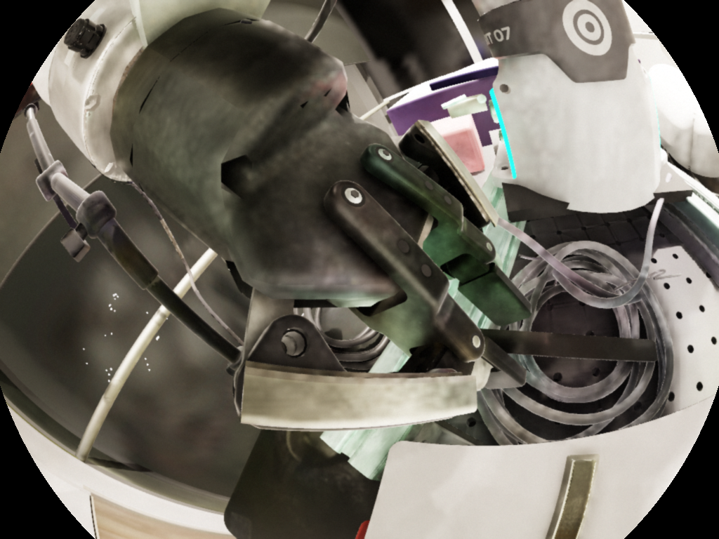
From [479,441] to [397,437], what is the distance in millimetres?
43

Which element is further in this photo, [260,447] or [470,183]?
[260,447]

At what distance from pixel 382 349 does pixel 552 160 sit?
0.613 feet

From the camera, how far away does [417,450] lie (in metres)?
0.08

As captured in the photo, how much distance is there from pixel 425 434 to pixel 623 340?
0.11m

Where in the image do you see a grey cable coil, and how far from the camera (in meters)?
(626, 296), 0.082 meters

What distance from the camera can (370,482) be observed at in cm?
12.7

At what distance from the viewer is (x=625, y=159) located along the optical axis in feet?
0.30

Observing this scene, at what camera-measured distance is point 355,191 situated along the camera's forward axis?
0.06 meters

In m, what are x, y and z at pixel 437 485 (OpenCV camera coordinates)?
(0.029, 0.079, 0.070)

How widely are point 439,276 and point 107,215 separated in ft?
0.68

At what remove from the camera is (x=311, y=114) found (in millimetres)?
65

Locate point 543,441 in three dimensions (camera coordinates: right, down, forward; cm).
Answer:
(8.2, 7.6, 7.7)

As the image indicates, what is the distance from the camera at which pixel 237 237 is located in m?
0.05

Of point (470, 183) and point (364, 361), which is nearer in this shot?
point (470, 183)

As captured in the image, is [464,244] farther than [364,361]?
No

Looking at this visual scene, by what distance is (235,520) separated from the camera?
0.13m

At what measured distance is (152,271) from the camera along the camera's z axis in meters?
0.15
